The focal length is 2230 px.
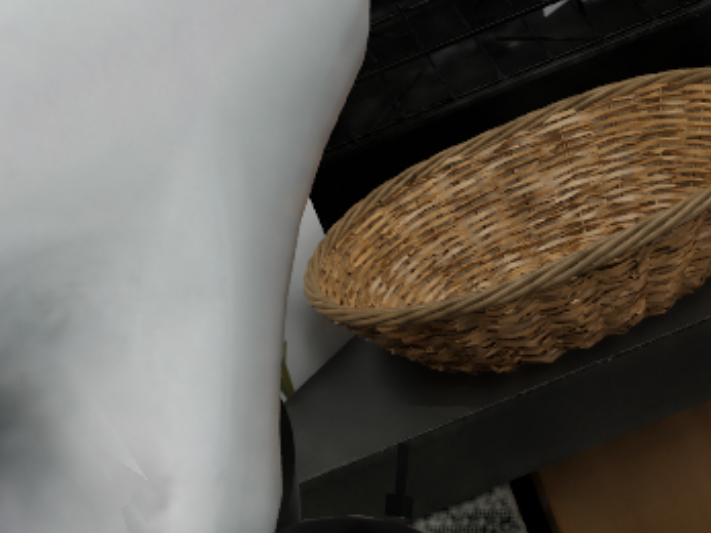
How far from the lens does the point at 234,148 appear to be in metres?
0.402

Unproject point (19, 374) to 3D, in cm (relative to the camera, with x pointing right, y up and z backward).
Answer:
(-5.9, -1.9, -39.7)

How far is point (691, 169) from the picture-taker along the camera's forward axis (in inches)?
40.04

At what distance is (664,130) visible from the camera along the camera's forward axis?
1025 mm

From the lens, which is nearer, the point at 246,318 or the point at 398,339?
the point at 246,318

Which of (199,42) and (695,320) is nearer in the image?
(199,42)

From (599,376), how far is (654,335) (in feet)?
0.097

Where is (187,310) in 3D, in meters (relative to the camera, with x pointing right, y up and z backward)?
(-0.030, -0.008, -0.400)

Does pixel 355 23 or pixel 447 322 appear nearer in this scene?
pixel 355 23

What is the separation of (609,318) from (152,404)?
56.1 centimetres

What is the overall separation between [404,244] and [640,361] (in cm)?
13.4

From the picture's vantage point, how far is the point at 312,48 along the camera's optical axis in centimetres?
41.8

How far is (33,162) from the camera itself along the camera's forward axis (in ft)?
1.225

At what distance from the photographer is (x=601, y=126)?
3.405ft

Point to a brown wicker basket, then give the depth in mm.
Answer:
(584, 193), 1039 mm

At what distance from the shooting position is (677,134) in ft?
3.366

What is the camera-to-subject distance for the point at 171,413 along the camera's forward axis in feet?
1.322

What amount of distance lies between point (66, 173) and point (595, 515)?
66.0cm
